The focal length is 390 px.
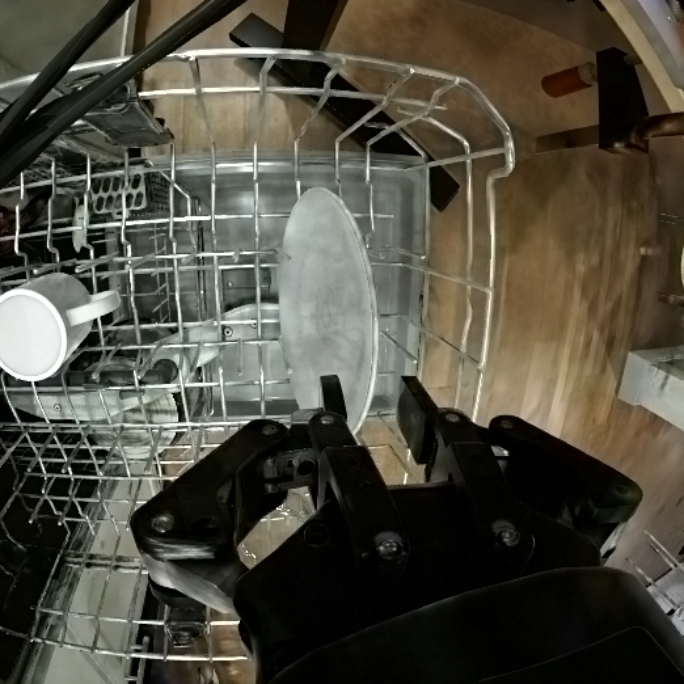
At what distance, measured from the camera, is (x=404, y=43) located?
0.837 meters

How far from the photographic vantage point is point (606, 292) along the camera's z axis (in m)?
1.226

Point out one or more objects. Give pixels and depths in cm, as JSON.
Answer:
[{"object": "dishwasher rack", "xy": [54, 401], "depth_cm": 38.1}, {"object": "white cup", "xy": [36, 347], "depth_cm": 25.6}]

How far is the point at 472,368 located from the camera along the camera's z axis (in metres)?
1.174

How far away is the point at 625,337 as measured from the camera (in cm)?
132.1

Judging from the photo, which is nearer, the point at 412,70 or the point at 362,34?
the point at 412,70

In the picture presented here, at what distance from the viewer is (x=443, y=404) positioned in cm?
118.9

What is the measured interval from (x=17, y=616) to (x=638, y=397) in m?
1.931

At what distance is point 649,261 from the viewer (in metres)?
1.247

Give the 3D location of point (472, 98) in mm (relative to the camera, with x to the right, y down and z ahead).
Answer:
(385, -673, 921)

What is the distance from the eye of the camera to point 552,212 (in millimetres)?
1080

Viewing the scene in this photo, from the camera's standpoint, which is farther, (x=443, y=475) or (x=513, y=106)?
(x=513, y=106)

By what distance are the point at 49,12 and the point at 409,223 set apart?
2.415 ft

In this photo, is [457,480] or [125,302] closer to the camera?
[457,480]

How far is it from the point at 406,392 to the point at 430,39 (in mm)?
1117

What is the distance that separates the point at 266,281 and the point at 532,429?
2.267ft

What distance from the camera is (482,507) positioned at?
8.0 cm

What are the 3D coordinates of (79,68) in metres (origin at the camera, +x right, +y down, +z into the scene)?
(-0.136, -0.146, 0.139)
